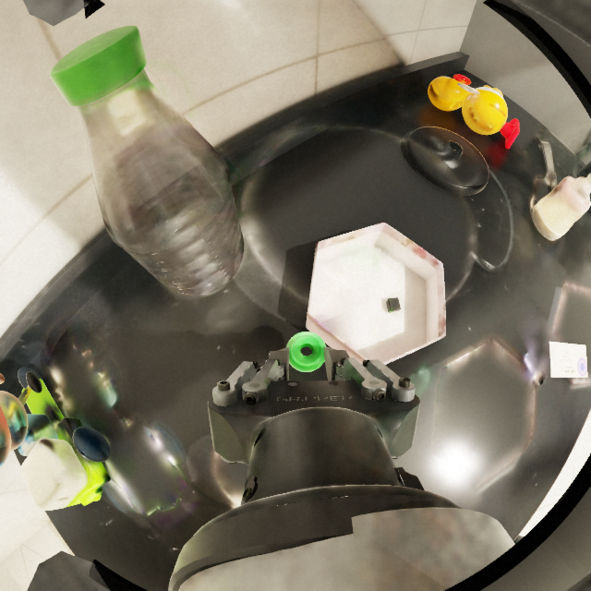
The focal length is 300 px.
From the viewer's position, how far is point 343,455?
0.066m

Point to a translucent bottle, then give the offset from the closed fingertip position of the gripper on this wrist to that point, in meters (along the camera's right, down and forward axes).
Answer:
[186, 186], offset (-0.083, -0.117, -0.053)

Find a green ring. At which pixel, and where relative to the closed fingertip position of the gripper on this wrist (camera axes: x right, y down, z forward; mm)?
(312,360), offset (4, 7, -10)

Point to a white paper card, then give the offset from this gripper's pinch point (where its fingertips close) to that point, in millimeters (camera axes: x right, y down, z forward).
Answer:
(567, 360), offset (363, 46, 44)

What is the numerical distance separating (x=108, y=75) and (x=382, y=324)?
12.13 inches

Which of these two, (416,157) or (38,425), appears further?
(416,157)

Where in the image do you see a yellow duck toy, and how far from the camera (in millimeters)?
(445, 93), 396 millimeters

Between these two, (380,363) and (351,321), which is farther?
(351,321)

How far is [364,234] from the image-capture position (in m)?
0.301

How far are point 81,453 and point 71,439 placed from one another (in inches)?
1.19

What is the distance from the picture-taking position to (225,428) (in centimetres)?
10.8

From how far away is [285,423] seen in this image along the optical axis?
0.285 ft

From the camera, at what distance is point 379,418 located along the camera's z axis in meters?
0.104

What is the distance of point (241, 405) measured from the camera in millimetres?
117

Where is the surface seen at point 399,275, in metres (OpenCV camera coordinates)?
(0.117, -0.022, 0.320)

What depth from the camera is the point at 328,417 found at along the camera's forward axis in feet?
0.278

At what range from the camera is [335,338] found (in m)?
0.256

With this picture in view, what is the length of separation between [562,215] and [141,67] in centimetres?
51.2

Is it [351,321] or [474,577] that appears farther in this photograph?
[351,321]

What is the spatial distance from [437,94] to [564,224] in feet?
1.022

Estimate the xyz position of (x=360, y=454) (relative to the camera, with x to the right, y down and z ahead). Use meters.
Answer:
(0.017, 0.041, 0.067)
